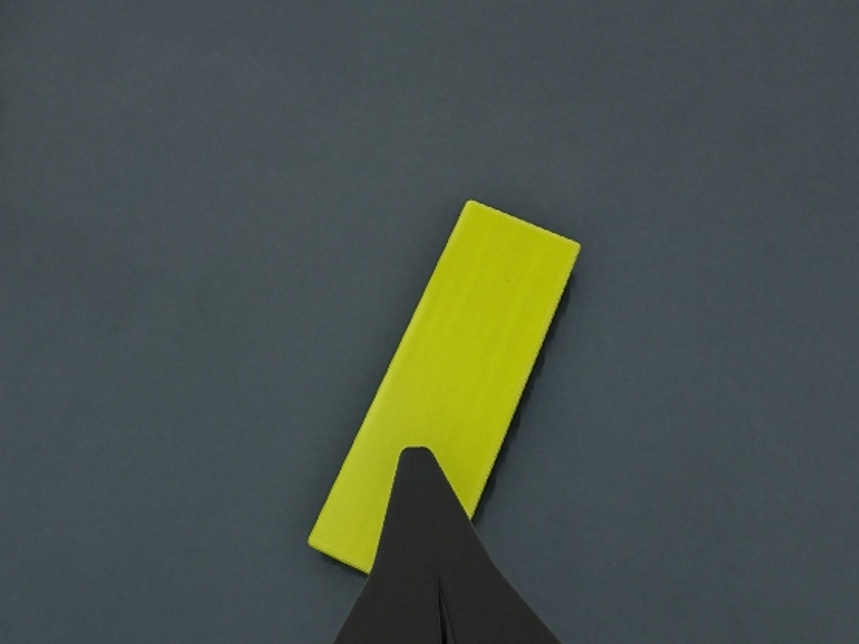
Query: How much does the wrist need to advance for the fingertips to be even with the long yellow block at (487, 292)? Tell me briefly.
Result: 5.3 cm in the pointing direction.
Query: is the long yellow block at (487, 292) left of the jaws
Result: No.
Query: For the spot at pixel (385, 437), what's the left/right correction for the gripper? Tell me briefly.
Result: Approximately 0.4 cm left.
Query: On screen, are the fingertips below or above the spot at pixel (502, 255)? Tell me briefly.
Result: The fingertips appear below the spot at pixel (502, 255) in the photo.
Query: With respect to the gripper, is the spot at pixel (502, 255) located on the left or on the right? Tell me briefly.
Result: Pretty sure it's right.
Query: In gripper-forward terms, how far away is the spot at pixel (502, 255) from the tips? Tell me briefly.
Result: Estimated 6.1 cm.
